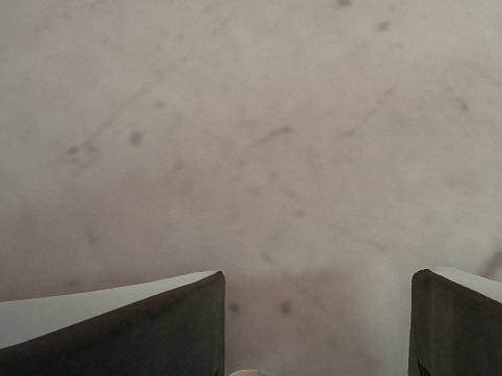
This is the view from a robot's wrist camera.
does the gripper need to shift left to line up with the spot at 125,196
Return a boolean.
True
Tell me the end-effector-frame translation to the spot at 334,185. Measure in cm. A rough figure will do.
0 cm right, 1 cm up and 3 cm forward, gripper frame.
By how much should the gripper move forward to bring its tips level with the spot at 125,196 (cm)? A rough figure will do.
3 cm.
